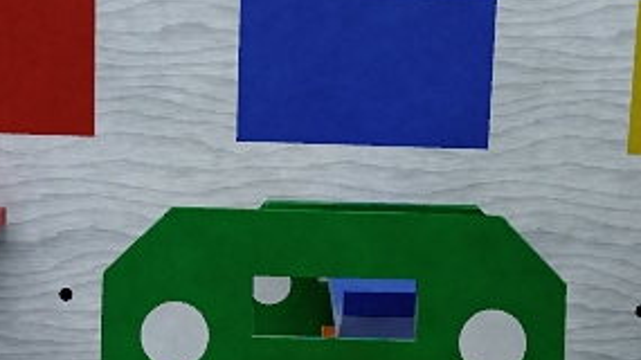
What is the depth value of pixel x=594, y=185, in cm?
about 38.4 centimetres
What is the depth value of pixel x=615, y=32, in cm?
about 37.8 centimetres
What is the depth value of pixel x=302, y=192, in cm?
about 38.2 centimetres
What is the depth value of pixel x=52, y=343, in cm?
about 38.6 centimetres
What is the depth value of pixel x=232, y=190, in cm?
about 38.1 centimetres
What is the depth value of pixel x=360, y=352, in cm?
about 21.7 centimetres
